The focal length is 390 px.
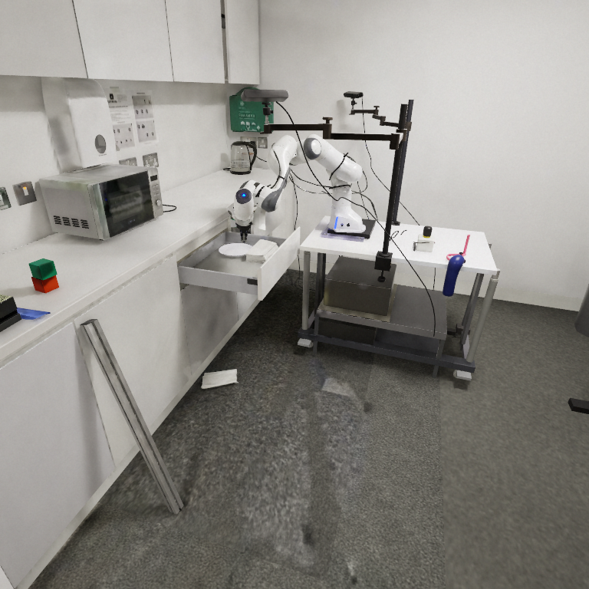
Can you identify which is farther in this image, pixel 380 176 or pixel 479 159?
pixel 380 176

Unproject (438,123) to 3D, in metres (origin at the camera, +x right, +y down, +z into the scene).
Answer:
(1.031, -1.229, 2.815)

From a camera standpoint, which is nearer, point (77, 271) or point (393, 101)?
point (77, 271)

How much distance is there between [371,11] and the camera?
2640 millimetres

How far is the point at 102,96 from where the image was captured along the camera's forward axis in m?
1.812

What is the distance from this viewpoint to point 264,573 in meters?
1.389

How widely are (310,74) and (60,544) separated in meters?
3.110

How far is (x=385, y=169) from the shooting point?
10.044 feet

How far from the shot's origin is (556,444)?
1.925 m

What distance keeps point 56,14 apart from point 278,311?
6.881 ft

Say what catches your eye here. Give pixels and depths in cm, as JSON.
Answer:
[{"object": "drawer", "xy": [247, 280], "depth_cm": 176.0}, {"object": "base door", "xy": [199, 306], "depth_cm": 206.8}, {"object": "grey microwave", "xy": [109, 202], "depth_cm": 170.4}, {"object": "small white plate", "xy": [227, 249], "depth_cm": 221.2}, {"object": "wall door", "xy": [185, 29], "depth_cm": 205.8}]

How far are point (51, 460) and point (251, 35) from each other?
284.4cm

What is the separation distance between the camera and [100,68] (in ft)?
5.163

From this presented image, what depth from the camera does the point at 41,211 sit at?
1.742 metres

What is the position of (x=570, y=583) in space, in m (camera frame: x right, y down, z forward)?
(0.972, 1.016, 1.381)

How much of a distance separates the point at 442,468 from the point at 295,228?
90.52 inches

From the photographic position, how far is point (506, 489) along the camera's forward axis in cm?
170.0

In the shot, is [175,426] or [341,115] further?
[341,115]
